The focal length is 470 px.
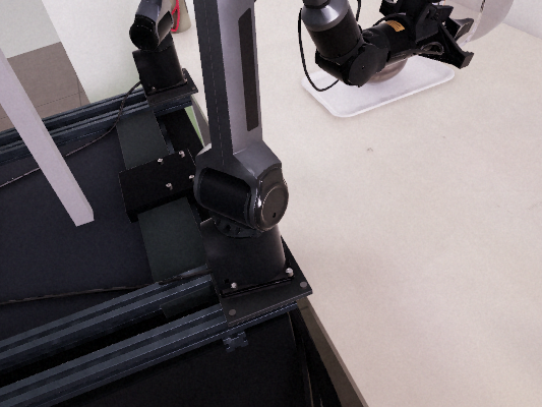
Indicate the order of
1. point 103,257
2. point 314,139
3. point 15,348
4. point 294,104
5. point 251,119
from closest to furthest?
1. point 251,119
2. point 15,348
3. point 103,257
4. point 314,139
5. point 294,104

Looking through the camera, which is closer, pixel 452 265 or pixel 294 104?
pixel 452 265

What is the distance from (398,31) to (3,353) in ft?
2.172

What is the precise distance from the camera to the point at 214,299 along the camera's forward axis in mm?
642

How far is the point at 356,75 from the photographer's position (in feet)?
2.005

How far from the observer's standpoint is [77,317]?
0.613m

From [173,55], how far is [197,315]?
616 millimetres

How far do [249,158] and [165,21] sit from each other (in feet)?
2.011

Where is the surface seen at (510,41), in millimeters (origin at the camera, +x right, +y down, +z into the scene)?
(500, -338, 1003)

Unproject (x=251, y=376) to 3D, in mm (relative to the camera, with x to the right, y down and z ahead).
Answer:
(-28, 249, 677)

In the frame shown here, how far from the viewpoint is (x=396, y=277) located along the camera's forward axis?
61.1 cm

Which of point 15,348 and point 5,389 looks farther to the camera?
point 15,348

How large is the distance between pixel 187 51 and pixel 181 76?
25.3 centimetres

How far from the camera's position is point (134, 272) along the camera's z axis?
69.2 centimetres

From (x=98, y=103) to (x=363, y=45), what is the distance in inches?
27.17

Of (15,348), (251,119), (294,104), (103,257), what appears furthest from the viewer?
(294,104)

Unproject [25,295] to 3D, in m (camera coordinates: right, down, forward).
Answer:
(-0.364, 0.137, 0.687)

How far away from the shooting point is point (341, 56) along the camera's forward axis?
588 millimetres

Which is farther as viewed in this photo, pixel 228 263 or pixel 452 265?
pixel 452 265

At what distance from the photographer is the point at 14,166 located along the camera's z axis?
959 mm

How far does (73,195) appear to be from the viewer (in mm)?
752

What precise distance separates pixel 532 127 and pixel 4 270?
2.894ft

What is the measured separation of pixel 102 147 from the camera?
96.4 cm
